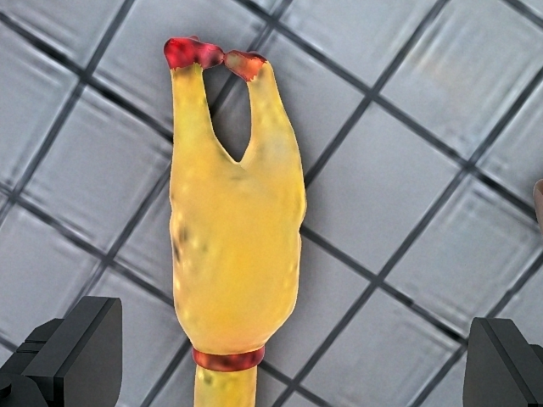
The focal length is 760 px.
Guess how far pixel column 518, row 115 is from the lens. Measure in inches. Roughly 9.2 in
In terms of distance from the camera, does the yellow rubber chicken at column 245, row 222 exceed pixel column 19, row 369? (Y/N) Y
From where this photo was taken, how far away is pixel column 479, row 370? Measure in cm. Roughly 14.2 cm
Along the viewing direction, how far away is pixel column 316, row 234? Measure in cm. Roughly 24.8 cm
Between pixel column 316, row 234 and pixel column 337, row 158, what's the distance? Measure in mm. Roughly 26 mm
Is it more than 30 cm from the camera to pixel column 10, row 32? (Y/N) N
